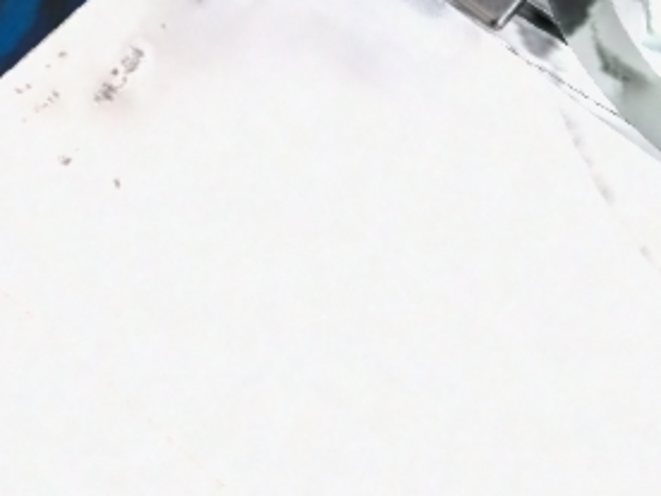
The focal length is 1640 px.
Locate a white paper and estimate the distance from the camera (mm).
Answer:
(281, 226), 638 mm

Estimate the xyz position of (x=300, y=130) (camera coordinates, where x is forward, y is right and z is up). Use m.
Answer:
(0.655, -0.012, 0.047)

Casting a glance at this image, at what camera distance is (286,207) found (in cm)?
64.1

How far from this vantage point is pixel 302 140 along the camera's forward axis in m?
0.65

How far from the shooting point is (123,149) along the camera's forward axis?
2.124ft

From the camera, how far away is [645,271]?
636 mm

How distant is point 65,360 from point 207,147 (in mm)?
102

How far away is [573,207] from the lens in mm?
648

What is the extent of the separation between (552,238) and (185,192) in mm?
144

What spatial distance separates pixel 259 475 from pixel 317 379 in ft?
0.14

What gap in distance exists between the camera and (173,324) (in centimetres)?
61.9

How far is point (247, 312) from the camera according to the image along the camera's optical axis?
0.62 m

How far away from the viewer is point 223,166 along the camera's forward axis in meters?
0.65

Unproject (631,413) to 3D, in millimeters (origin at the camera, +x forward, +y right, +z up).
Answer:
(611, 111, -61)
